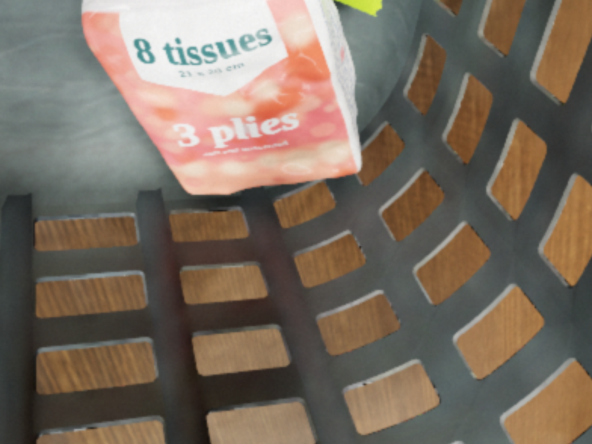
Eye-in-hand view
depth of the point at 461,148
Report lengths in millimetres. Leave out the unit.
306
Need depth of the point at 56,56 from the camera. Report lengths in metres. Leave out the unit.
0.218
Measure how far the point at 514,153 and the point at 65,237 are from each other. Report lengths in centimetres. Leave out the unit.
17.2
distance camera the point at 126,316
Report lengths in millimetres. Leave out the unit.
199
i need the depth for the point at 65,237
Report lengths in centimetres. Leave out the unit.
28.6
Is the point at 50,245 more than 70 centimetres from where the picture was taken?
No
